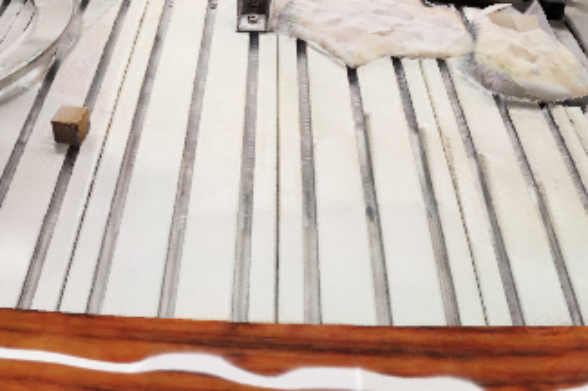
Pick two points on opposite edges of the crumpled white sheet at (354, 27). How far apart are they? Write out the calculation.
Real size ≈ 17.3 cm
Endpoints: (271, 16), (463, 43)
Size in pixels = √((463 − 271)² + (43 − 16)²) = 194 px
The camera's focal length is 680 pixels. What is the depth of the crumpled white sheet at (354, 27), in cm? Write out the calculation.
Distance = focal length × real size ÷ size in pixels = 680 × 17.3 ÷ 194 = 60.6 cm
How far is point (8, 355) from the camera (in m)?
0.341
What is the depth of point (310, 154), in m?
0.476
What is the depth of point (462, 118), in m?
0.509
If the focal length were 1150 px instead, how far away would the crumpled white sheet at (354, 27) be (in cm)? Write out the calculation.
Distance = focal length × real size ÷ size in pixels = 1150 × 17.3 ÷ 194 = 102.6 cm
